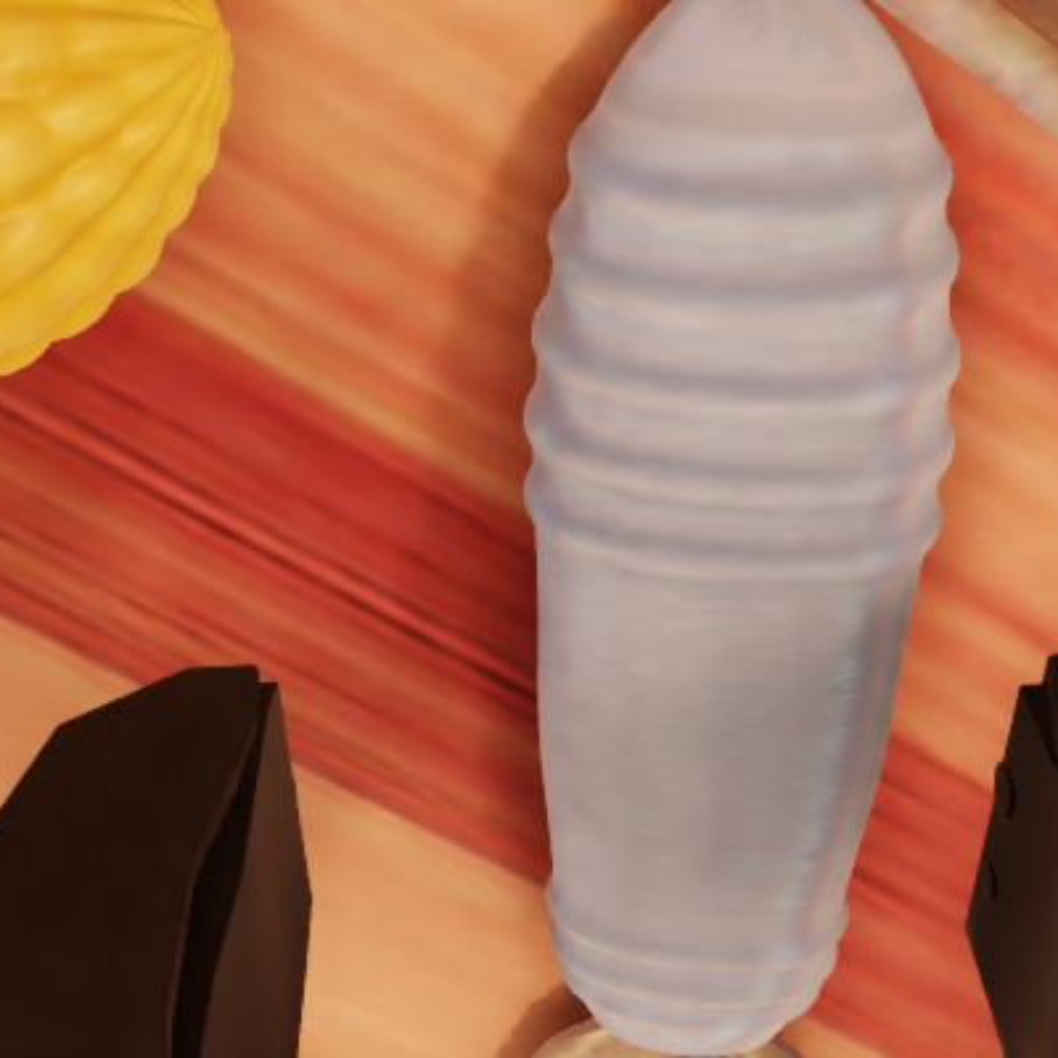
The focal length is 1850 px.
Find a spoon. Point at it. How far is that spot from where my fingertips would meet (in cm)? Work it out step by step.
Where the fingertips would meet: pixel (650, 802), depth ≈ 10.8 cm
Spoon: pixel (731, 498), depth ≈ 10.4 cm
Ahead = object depth − fingertip depth = 10.4 − 10.8 = -0.4 cm
Right of the fingertips ≈ 0.4 cm
Down from the fingertips ≈ -1.8 cm
Total distance = √(ahead² + right² + down²) = √((-0.4)² + 0.4² + (-1.8)²) = 1.9 cm
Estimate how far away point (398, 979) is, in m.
0.158
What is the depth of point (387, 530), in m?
0.128
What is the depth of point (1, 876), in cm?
8.6
